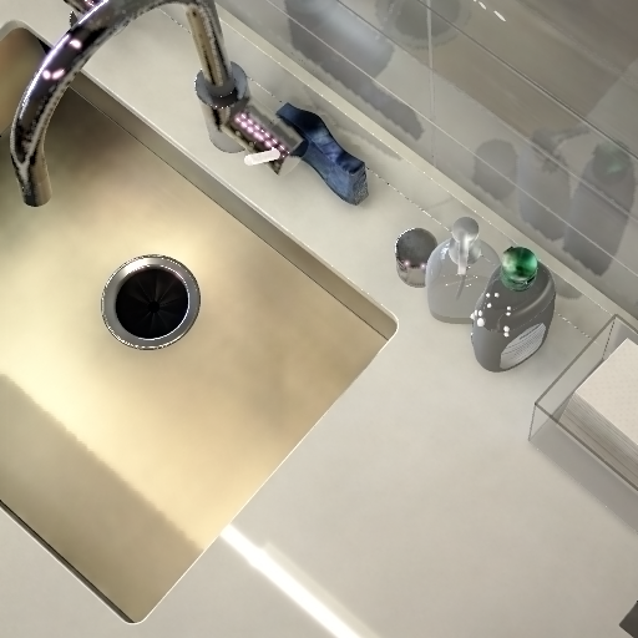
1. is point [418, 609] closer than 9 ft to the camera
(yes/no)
yes
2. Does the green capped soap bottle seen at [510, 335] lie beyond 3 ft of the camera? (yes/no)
yes
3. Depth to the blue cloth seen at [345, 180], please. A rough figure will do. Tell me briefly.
5 ft, roughly.
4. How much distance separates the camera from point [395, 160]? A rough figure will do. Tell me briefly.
Point [395, 160] sits about 5 ft away.
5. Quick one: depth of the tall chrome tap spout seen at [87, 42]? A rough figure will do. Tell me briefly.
Around 4 ft.
